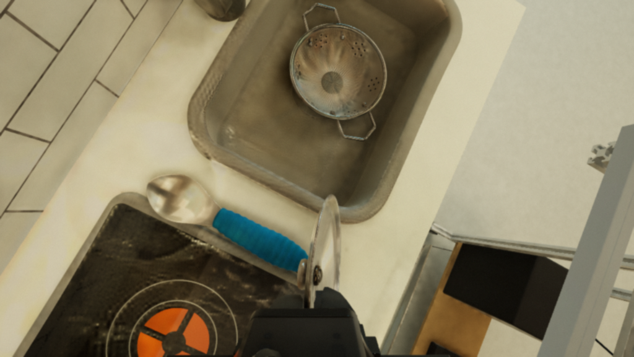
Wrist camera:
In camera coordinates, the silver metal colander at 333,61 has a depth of 348 mm.
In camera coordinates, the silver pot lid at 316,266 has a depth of 186 mm.
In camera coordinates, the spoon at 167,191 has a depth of 245 mm.
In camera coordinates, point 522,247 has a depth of 673 mm.
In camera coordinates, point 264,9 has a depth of 272 mm.
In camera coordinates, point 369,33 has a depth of 361 mm.
